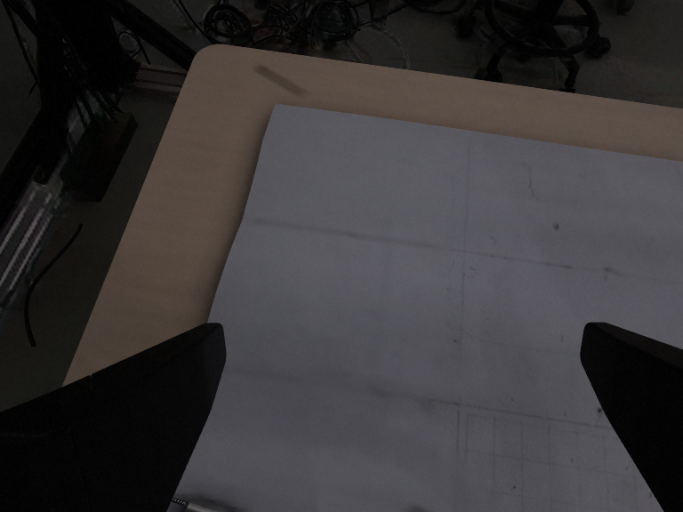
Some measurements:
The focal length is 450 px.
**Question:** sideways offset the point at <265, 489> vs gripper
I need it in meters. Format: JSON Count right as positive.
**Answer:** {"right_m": -0.073}

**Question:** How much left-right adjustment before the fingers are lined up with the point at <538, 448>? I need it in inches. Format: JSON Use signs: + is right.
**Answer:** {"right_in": 4.6}

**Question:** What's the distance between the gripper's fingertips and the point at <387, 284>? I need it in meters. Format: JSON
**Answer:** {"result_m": 0.259}

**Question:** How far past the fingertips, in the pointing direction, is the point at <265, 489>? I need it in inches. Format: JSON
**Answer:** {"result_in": 5.3}

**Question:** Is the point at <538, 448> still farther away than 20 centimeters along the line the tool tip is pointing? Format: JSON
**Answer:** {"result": false}

